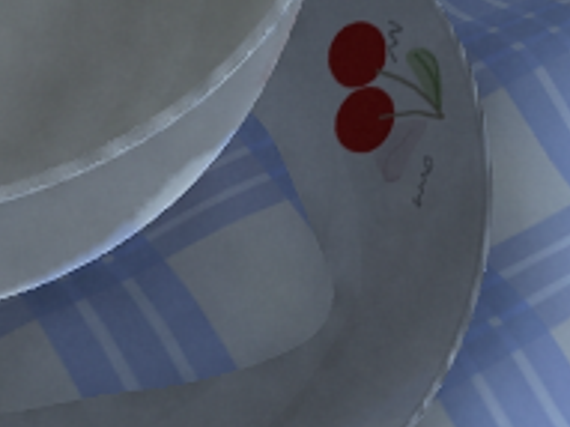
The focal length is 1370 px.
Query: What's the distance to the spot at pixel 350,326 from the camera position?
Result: 26.2 centimeters
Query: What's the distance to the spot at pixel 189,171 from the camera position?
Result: 19.6 centimeters
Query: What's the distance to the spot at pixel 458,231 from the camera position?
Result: 25.8 centimeters
